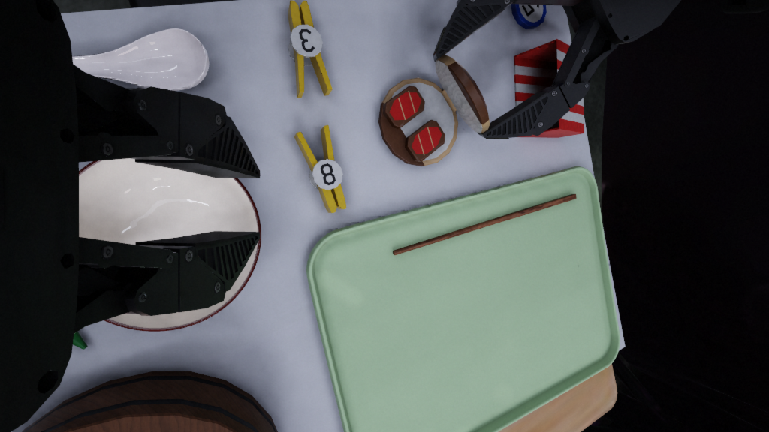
The peg at <300, 52>, the red-topped brown toy food at <423, 136>: which is nearer to the fingertips?
peg
The green tray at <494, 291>, the brown wooden chopstick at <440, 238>: which is nearer to the fingertips?
brown wooden chopstick
Pixel <497, 215>, pixel <200, 76>: which is nearer to the fingertips?
pixel <200, 76>
Determine, in the wrist camera frame, whether the TCP must shift up or down to point straight at pixel <387, 259>.
down
From the tips of the fingers, how far forward along the approach axis is pixel <387, 259> (cm)?
13.2
need to line the fingers up with pixel <387, 259>, which way, left or right?
right
